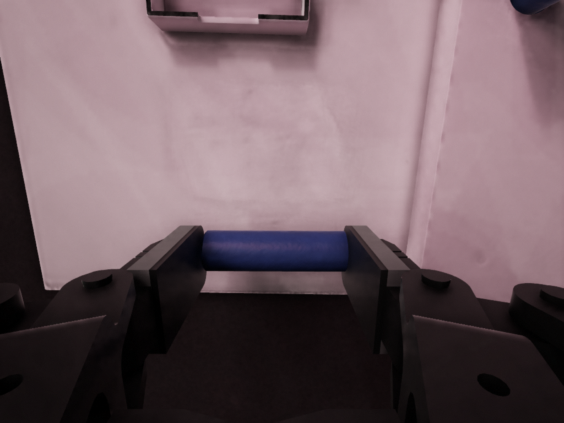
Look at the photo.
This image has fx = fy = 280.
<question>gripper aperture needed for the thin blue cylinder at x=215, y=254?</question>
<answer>~1.4 cm</answer>
